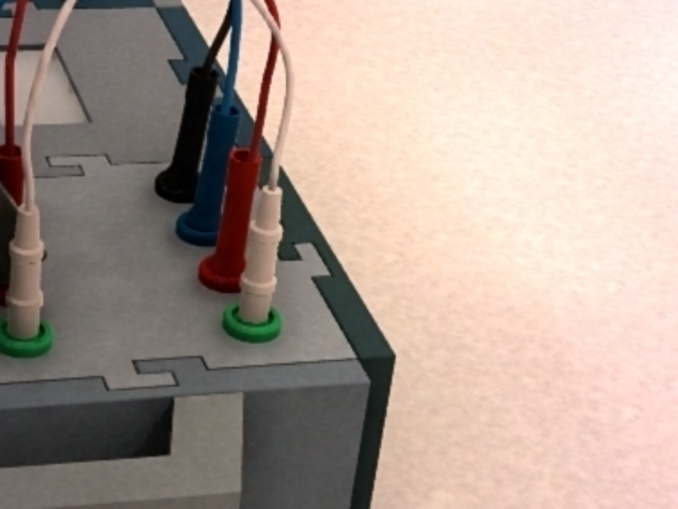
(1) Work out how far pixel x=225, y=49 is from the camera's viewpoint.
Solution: Looks like 843 millimetres.
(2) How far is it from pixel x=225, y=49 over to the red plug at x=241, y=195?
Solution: I'd say 331 millimetres.
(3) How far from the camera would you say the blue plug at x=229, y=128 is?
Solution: About 537 millimetres from the camera.
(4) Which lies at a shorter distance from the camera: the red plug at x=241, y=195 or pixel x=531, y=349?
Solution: Pretty sure it's the red plug at x=241, y=195.
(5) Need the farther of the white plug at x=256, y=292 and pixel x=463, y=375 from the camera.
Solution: Probably pixel x=463, y=375.
